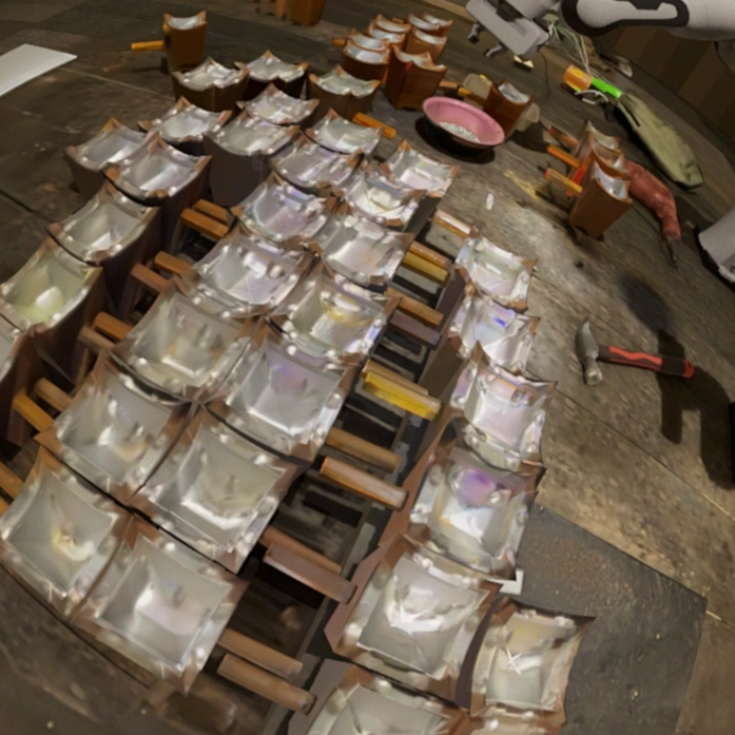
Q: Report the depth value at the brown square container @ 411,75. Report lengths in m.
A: The depth is 0.758 metres.
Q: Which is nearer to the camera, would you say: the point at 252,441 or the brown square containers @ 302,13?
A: Should be the point at 252,441.
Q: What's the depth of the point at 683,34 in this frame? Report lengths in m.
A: That's 0.543 metres.
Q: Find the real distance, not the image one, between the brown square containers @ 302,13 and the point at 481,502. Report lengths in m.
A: roughly 1.295 metres
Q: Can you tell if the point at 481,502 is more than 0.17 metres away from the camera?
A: yes
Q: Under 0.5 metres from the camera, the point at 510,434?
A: yes
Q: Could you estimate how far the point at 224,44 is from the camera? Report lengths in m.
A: It's 0.865 metres away.
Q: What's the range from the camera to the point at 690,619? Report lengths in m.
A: Somewhere near 0.426 metres.
